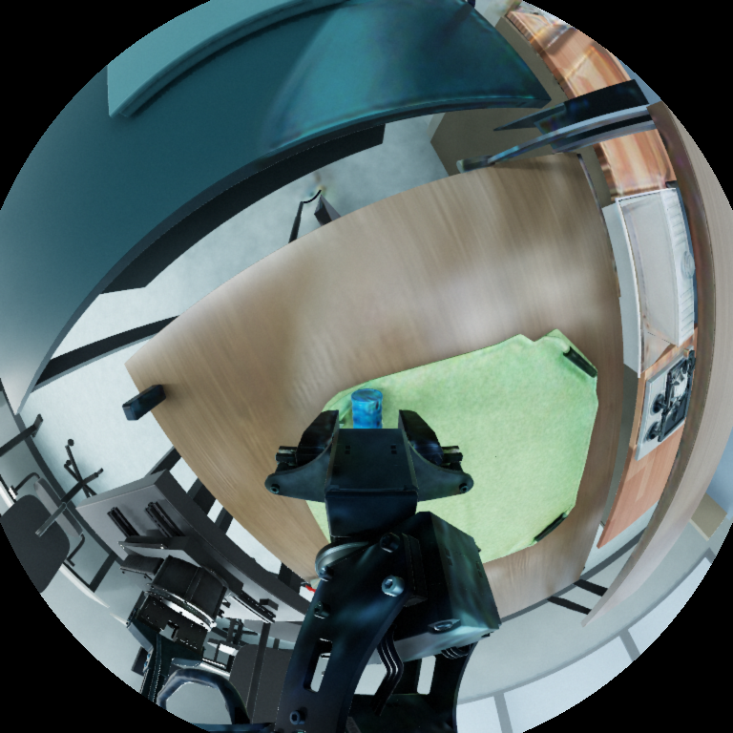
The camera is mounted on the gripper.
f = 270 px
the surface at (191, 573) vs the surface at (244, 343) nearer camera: The surface at (244, 343)
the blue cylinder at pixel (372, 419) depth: 7.3 inches
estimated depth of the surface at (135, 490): 11.1 inches
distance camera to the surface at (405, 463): 3.4 inches
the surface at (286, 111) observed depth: 5.0 inches
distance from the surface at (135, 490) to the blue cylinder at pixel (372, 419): 15.7 inches
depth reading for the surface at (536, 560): 12.0 inches
